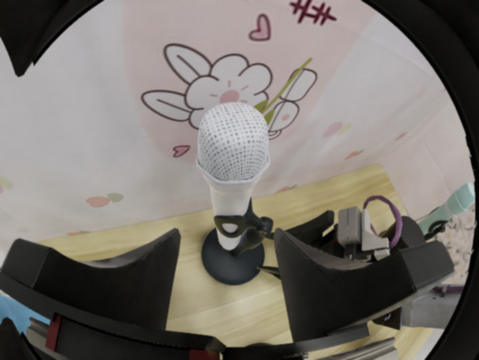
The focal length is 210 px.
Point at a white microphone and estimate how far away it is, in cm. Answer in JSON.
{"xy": [242, 148], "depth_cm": 10.7}
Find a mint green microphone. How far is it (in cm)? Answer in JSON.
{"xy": [464, 200], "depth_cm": 21.3}
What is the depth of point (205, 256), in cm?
33.2
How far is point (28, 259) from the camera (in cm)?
2.9
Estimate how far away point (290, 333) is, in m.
0.304
